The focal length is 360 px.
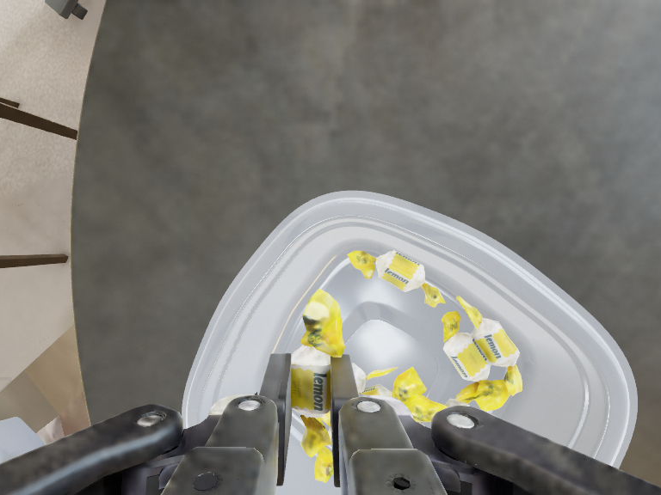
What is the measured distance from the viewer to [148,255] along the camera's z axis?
0.241 meters

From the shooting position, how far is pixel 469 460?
0.065 m

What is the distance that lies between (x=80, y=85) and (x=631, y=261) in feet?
4.754

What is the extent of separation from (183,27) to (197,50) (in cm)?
1.9

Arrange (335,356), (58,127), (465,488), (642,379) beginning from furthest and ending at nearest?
1. (58,127)
2. (642,379)
3. (335,356)
4. (465,488)

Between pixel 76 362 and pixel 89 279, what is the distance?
3.891ft

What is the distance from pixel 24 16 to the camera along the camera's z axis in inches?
45.90

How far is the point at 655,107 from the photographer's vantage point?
0.182 metres

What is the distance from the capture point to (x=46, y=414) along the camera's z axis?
1188mm

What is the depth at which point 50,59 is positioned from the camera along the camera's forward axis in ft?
3.766

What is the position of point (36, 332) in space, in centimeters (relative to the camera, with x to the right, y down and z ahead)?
(-101.6, 29.2, 118.8)

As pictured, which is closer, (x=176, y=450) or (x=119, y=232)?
(x=176, y=450)

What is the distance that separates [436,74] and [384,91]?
2.9 cm

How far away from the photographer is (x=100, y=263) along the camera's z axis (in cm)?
24.9

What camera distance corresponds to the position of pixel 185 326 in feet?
0.775

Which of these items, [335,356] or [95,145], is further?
[95,145]

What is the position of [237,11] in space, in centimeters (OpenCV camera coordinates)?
(-5.9, -15.0, 22.4)
